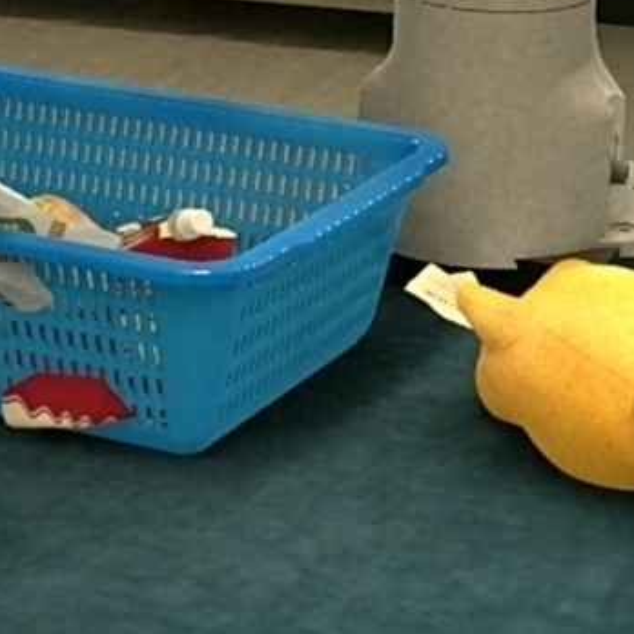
Given 0.8 m, is the red pouch at (50, 398) nearer the camera than that? True or false? false
Is point (50, 206) less than 0.7 m out from the lens? True or false? false
Which of these is closer to the viewer: point (336, 472) or point (541, 46)? Reply in plain English. Point (336, 472).
How far away does the blue basket at (243, 356) sit from the point where this was shot? [metres] Reply in plain English. Estimated at 1.25 m.
Please tell me the depth of point (241, 512) as seen from the camera. [metres] Reply in plain English. The camera is 1.19 m from point (241, 512).
